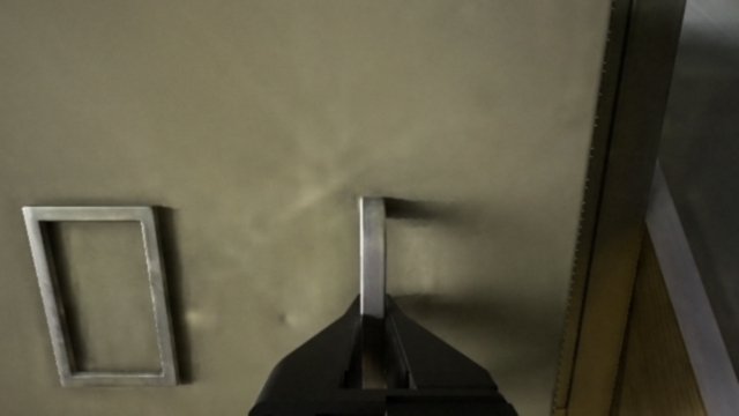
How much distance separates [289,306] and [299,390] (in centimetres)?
8.8

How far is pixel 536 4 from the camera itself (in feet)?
0.485

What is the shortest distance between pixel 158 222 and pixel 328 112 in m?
0.087

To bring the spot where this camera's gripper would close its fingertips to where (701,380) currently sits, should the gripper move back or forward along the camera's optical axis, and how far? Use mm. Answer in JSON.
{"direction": "forward", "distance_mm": 85}

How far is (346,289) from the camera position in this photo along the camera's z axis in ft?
0.576

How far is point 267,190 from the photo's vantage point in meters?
0.163

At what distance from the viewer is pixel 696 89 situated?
387 millimetres

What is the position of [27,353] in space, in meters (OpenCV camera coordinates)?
(-0.160, 0.068, 0.180)

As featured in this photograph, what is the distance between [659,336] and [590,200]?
11.3cm

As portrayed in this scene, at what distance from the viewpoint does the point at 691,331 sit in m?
0.270

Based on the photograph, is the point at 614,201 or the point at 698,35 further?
the point at 698,35

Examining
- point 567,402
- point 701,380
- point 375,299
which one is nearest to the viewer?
point 375,299

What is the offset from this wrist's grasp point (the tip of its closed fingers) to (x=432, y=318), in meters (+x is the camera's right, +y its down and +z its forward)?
(0.027, 0.007, 0.009)

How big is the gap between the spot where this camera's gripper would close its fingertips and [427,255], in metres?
0.033

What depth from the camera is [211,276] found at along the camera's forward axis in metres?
0.172

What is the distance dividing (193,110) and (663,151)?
0.398m

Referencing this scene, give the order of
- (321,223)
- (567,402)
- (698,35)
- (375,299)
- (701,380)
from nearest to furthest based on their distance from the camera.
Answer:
1. (375,299)
2. (321,223)
3. (701,380)
4. (567,402)
5. (698,35)

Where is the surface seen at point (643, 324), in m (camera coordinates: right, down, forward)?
(0.218, 0.092, 0.305)

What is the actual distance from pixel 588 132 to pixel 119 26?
7.51 inches

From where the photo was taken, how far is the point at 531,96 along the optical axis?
156 mm

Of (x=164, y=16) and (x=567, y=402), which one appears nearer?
(x=164, y=16)

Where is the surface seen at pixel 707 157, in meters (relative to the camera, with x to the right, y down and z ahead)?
(0.312, -0.046, 0.355)

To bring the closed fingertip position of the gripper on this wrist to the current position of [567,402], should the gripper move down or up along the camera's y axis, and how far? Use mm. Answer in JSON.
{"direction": "down", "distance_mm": 130}

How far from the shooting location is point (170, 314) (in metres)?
0.174

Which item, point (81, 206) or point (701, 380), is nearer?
point (81, 206)

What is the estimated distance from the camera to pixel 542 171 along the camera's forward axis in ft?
0.538

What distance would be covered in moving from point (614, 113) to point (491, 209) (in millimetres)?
184
